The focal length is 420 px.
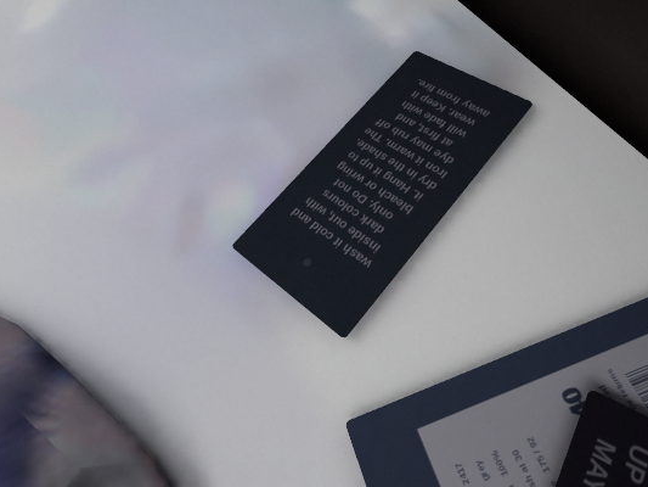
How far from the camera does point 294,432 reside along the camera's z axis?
0.135 m

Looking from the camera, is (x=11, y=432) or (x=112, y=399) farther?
(x=112, y=399)

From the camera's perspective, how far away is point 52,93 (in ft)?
0.750

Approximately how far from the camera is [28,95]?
231 mm

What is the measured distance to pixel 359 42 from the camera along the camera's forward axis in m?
0.201

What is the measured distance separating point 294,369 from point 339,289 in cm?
3.1

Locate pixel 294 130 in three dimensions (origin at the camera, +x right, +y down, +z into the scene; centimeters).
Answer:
(-1.3, -5.0, 18.6)

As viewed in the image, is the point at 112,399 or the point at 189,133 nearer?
the point at 112,399

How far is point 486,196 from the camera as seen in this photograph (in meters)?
0.155

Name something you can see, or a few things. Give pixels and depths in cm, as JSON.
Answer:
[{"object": "black tag card", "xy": [339, 255], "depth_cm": 15.4}]

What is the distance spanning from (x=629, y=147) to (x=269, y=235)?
140 millimetres

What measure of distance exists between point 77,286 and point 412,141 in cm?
14.8

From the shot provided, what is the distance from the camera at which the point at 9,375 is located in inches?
5.77

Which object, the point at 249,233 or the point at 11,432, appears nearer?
the point at 11,432

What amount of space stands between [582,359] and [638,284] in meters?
0.034

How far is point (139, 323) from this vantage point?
6.38 inches

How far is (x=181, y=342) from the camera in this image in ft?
0.510

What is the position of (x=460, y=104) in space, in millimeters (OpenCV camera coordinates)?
(56, -58, 171)
